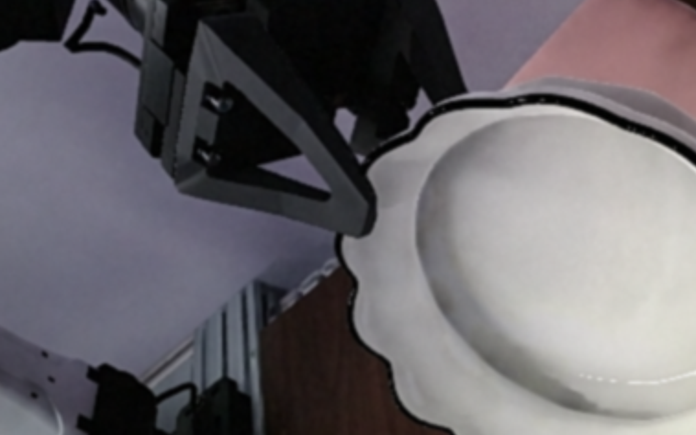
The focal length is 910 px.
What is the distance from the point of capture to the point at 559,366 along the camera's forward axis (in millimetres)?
321

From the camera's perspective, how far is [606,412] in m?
0.310

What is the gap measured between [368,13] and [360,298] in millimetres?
104

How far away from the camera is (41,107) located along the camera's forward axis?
0.737 metres

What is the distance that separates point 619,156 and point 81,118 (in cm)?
56.7

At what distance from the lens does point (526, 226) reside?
30.1 centimetres

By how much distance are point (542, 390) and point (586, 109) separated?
0.130m

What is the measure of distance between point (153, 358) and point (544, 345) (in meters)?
0.689

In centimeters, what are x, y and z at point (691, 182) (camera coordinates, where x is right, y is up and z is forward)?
(10.0, 1.0, 26.4)

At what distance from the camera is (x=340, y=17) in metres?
0.321

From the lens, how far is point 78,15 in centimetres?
69.0

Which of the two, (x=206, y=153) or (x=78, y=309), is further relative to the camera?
(x=78, y=309)

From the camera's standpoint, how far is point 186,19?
0.980 ft

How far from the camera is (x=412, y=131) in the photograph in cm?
26.0

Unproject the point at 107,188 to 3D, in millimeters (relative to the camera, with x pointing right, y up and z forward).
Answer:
(-210, 26, 797)

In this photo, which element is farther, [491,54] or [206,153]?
[491,54]
